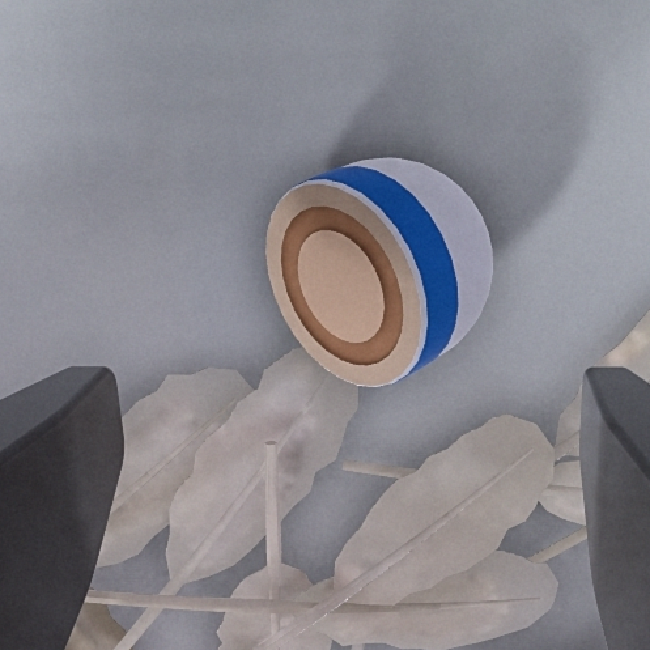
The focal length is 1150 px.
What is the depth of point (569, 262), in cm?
16.4
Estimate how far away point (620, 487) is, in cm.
9.3
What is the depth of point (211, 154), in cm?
14.9
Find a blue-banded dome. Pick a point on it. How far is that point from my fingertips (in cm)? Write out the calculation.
Where the fingertips would meet: at (351, 416), depth ≈ 11.5 cm
Blue-banded dome: at (400, 301), depth ≈ 13.3 cm
Ahead = object depth - fingertip depth = 13.3 - 11.5 = 1.8 cm
Right of the fingertips ≈ 0.4 cm
Down from the fingertips ≈ -1.1 cm
Total distance = √(ahead² + right² + down²) = √(1.8² + 0.4² + (-1.1)²) = 2.1 cm
